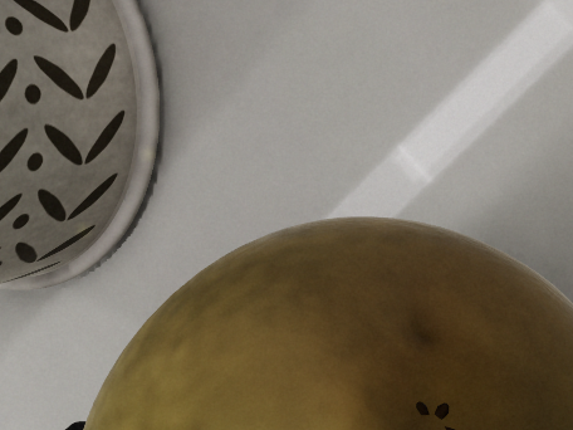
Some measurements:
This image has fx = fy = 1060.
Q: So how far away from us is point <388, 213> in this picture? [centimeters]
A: 19.3 cm
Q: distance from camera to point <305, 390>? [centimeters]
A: 9.9 cm
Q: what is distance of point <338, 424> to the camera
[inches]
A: 3.8 in
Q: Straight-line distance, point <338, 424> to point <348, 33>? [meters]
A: 0.105 m
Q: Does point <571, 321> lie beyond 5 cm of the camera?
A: yes
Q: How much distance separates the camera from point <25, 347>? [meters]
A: 0.248 m
